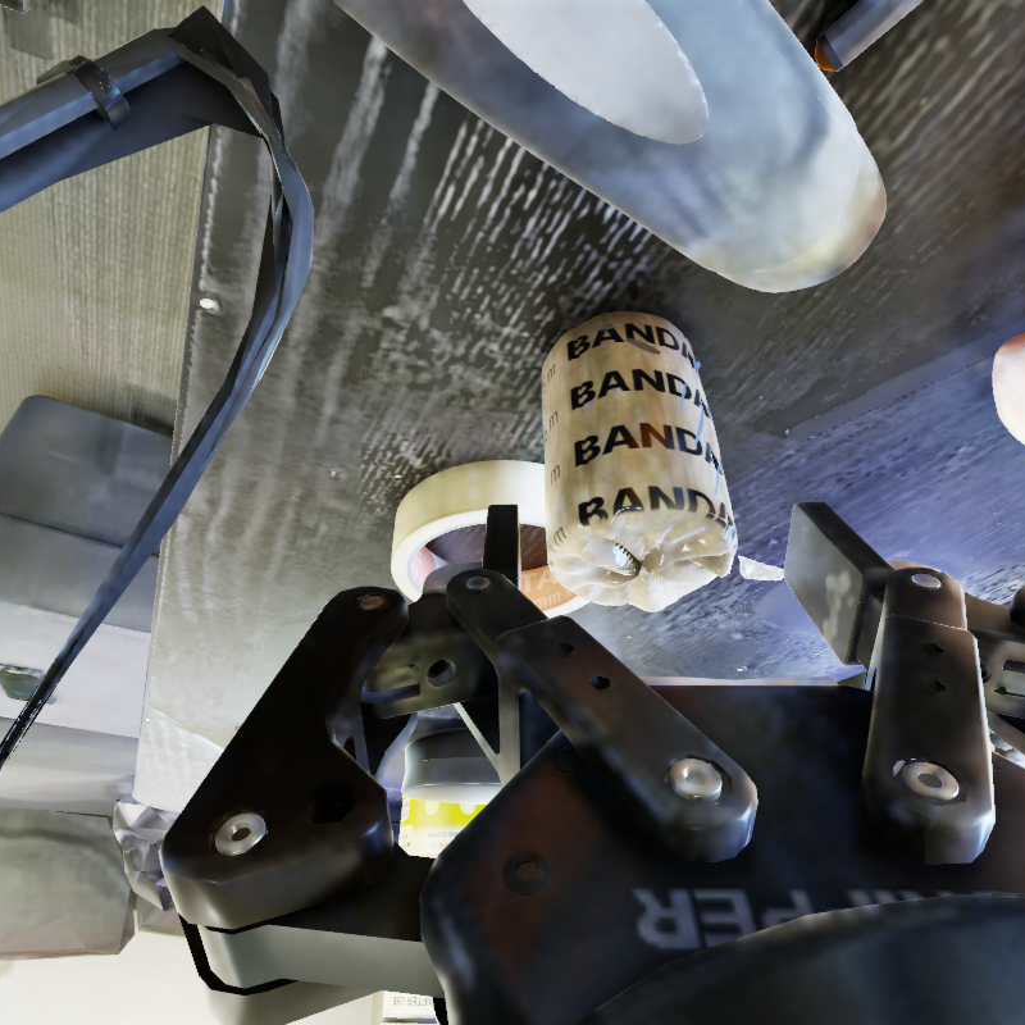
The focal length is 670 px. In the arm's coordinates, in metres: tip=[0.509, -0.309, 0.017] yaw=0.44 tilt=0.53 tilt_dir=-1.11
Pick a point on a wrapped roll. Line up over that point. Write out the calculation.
Wrapped roll: at (613, 422)
Spot straight below the gripper: (619, 341)
Offset right in the image ≈ -0.008 m
Offset up in the image ≈ 0.014 m, after correcting for the viewing angle (in raw pixels, the point is below the landing spot)
Image right, in the arm's axes = (cos(yaw), sin(yaw)) = (cos(0.44), sin(0.44)) = (0.905, 0.426)
Image up, in the arm's axes = (-sin(yaw), cos(yaw)) = (-0.426, 0.905)
Move = offset right × image right + offset up × image up = -0.008 × (0.905, 0.426) + 0.014 × (-0.426, 0.905) = (-0.013, 0.009) m
New position = tip + move = (0.509, -0.309) + (-0.013, 0.009) = (0.496, -0.300) m
Length of the move = √((-0.013)² + 0.009²) = 0.016 m
Already lined up (within 0.02 m)? 0.016 < 0.02, so yes
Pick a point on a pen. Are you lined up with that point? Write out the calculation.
Pen: at (839, 46)
Spot straight below the gripper: (619, 341)
Offset right in the image ≈ 0.036 m
Offset up in the image ≈ 0.084 m
Image right, in the arm's axes = (cos(yaw), sin(yaw)) = (cos(0.44), sin(0.44)) = (0.905, 0.426)
Image up, in the arm's axes = (-sin(yaw), cos(yaw)) = (-0.426, 0.905)
Move = offset right × image right + offset up × image up = 0.036 × (0.905, 0.426) + 0.084 × (-0.426, 0.905) = (-0.003, 0.091) m
New position = tip + move = (0.509, -0.309) + (-0.003, 0.091) = (0.506, -0.218) m
Length of the move = √((-0.003)² + 0.091²) = 0.091 m
Lined up (within 0.02 m)? 0.091 ≥ 0.02, so no
